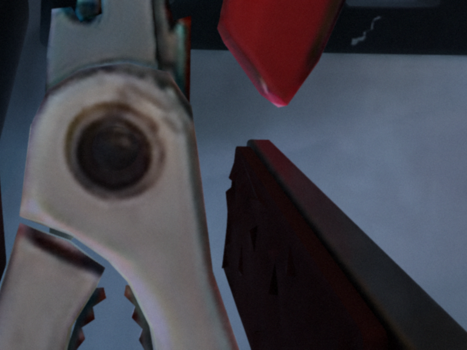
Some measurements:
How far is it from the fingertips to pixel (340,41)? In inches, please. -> 8.7 inches.
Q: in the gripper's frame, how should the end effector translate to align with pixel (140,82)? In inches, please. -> Right 0.2 inches, up 0.7 inches.
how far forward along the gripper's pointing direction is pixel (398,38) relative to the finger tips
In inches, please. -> 7.0 inches.
